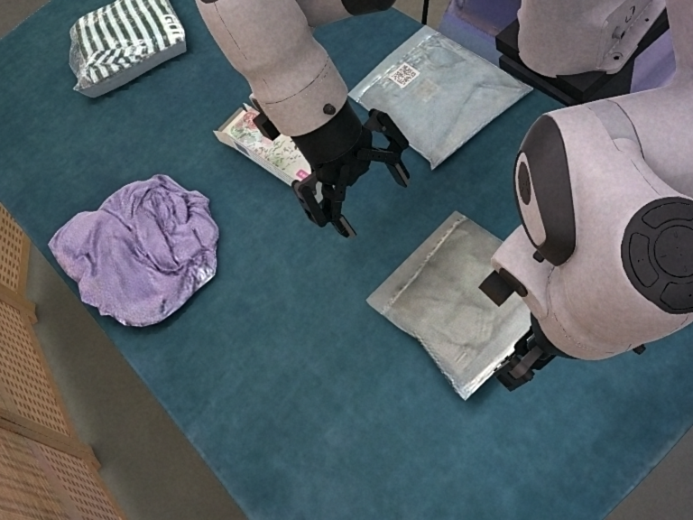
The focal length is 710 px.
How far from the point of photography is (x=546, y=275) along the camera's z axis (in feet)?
1.88

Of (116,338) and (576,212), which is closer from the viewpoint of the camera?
(576,212)

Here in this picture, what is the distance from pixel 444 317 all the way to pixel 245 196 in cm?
37.6

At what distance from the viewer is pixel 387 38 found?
3.821 ft

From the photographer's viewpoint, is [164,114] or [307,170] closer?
[307,170]

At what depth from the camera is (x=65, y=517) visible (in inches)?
53.30

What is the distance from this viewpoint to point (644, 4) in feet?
3.33

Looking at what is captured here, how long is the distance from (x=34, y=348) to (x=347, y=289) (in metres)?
1.22

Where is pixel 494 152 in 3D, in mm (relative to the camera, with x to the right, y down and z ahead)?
(211, -153, 1012)

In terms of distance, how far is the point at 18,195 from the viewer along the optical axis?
1.21 m

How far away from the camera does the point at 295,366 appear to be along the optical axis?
93.4cm

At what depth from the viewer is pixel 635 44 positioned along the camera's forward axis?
100.3cm

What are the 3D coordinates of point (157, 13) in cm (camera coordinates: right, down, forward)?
(-33.7, -43.8, 127.0)

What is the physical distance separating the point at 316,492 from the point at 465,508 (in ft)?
0.58

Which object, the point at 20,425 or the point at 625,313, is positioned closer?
the point at 625,313

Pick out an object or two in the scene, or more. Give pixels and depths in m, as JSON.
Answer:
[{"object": "purple cloth", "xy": [139, 250], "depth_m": 1.031}, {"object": "light grey blue bag", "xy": [448, 83], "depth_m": 1.072}]

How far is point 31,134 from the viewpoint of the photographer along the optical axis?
126.9 centimetres

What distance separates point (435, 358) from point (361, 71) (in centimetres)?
51.1
